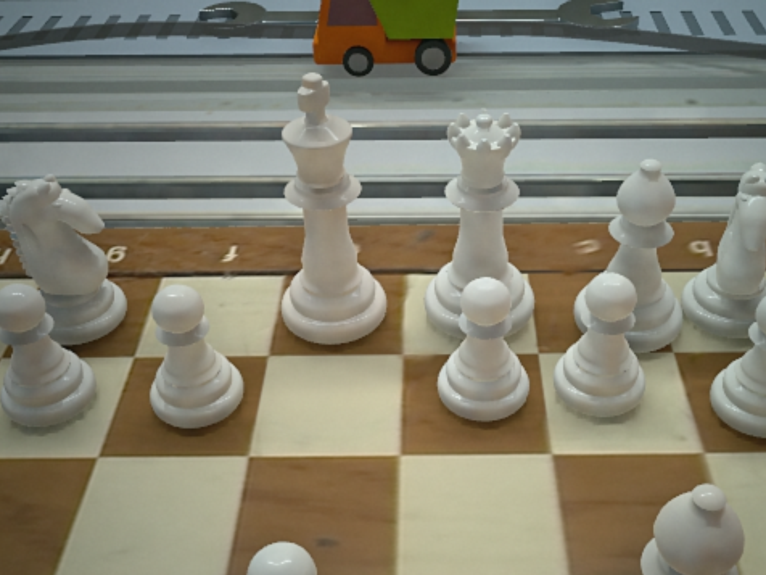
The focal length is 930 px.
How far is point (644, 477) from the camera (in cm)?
15.3
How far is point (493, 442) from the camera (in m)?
0.159
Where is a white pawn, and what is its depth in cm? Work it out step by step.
Position in the image: (201, 374)
Endpoints: (196, 289), (196, 428)
Size in the image = 428 - 289 = 139 px
Physical size: about 2.5 cm
Distance = focal length * physical size / size in the image = 930 * 2.5 / 139 = 16.7 cm
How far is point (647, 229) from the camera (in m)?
0.166
